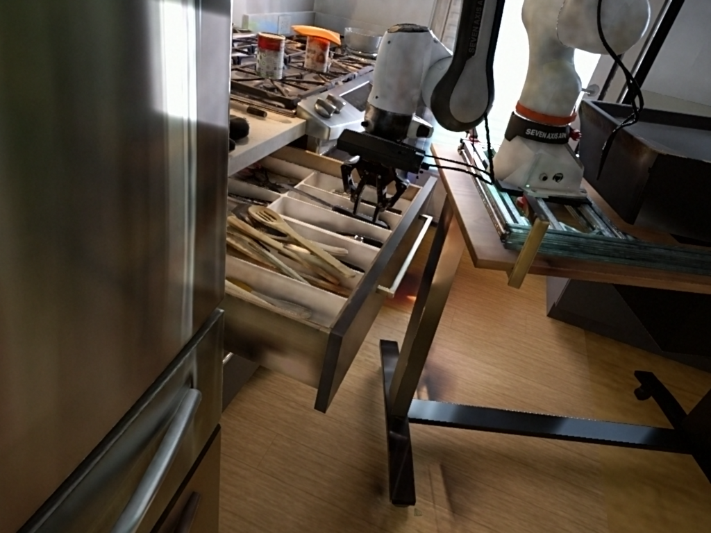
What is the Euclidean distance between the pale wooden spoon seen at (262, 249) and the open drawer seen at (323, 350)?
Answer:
approx 276 mm
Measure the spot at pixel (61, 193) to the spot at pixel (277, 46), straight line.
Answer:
About 1120 mm.
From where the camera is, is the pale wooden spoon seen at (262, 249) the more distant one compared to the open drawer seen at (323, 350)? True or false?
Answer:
true
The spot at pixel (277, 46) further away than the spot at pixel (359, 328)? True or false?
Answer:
true
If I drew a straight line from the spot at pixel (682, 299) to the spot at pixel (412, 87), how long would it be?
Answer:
Estimated: 791 mm.
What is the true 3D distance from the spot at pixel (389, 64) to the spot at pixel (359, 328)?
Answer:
My estimate is 432 mm.
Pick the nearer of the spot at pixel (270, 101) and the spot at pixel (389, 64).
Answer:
The spot at pixel (389, 64) is nearer.
